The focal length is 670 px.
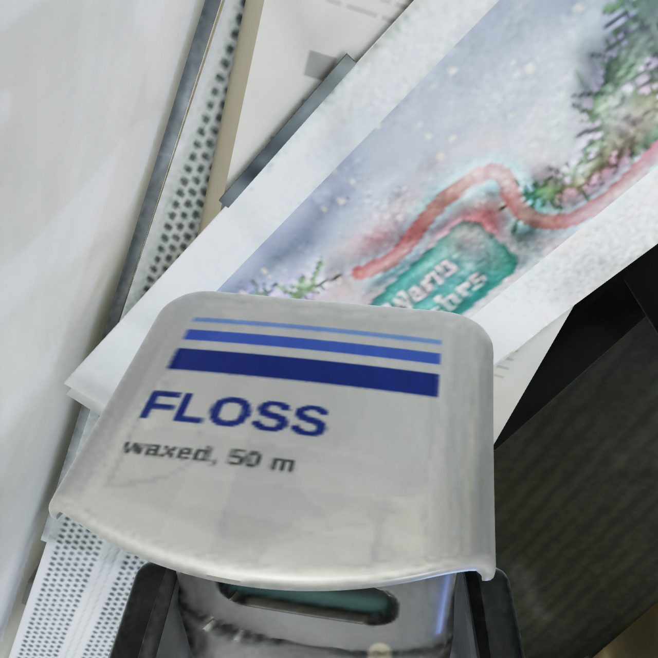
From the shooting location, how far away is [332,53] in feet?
0.671

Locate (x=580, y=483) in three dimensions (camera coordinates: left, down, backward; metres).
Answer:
(-0.386, 0.238, -1.025)

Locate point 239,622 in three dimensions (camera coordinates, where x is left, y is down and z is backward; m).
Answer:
(0.012, 0.041, -0.093)

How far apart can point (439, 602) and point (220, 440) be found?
40mm

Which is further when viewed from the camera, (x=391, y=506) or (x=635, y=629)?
(x=635, y=629)

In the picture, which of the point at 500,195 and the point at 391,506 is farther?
the point at 500,195

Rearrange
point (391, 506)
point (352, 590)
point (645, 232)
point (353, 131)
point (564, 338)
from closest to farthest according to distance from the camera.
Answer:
1. point (391, 506)
2. point (352, 590)
3. point (353, 131)
4. point (645, 232)
5. point (564, 338)

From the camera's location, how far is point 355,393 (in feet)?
0.212

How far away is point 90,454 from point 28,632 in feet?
1.516

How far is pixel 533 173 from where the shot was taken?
0.730ft

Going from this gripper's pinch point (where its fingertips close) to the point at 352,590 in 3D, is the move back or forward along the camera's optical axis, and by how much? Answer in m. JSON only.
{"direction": "back", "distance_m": 0.018}

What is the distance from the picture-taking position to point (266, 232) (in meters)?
0.236

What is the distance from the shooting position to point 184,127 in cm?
26.0

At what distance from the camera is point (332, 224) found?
234 mm

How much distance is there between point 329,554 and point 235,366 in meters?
0.024

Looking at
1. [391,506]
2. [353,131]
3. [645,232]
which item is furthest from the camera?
[645,232]

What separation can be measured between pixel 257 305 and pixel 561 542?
114.1 cm

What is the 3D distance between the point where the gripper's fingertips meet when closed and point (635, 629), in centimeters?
127.7

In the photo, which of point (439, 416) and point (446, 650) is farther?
point (446, 650)

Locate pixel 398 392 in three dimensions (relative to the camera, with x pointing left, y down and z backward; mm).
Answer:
(-7, 6, -65)

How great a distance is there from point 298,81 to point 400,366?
0.539 ft

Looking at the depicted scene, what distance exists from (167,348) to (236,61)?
0.643 feet

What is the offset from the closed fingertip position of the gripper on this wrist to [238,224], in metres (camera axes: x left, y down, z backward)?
(0.030, -0.079, -0.132)

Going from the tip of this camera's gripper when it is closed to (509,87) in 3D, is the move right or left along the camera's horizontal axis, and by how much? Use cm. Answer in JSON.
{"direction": "right", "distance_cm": 5.7}

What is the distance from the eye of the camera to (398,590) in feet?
0.266

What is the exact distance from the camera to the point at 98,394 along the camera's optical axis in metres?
0.281

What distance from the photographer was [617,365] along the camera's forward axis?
913mm
